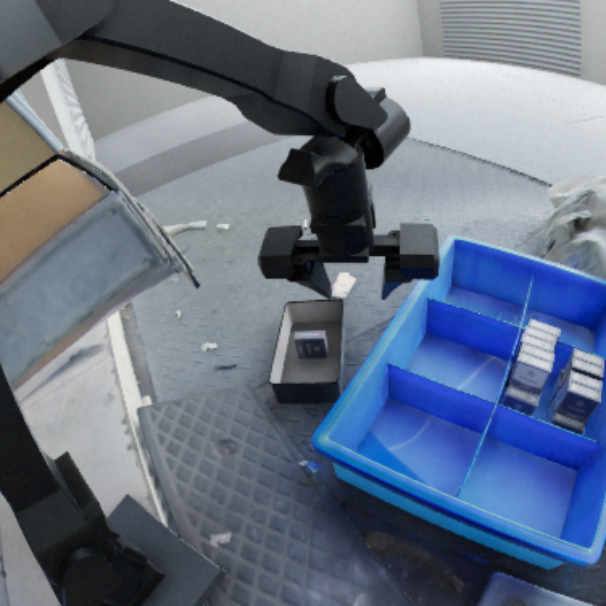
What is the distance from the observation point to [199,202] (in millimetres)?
1195

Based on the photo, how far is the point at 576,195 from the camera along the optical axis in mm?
574

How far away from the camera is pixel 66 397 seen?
476mm

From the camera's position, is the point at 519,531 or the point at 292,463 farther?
the point at 292,463

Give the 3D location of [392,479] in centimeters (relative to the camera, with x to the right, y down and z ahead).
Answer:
(8.4, 16.1, 30.9)

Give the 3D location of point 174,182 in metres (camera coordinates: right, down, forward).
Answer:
(-0.533, -0.512, 1.450)

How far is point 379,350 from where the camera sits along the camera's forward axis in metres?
0.430

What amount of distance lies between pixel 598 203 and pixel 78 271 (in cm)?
79.8

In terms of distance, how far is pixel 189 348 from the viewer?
25.12 inches

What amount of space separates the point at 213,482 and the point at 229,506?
3.7cm

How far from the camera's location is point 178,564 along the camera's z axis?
267 mm

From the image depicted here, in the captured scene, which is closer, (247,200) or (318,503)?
(318,503)

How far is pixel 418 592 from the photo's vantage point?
289mm

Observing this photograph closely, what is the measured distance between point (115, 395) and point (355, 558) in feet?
1.233

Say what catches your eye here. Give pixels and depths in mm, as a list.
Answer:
- open rectangular container (323, 379): 534 mm
- small box (585, 400): 326 mm

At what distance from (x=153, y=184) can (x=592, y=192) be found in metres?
1.670

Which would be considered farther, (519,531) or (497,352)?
(497,352)

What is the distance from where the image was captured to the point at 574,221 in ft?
1.820
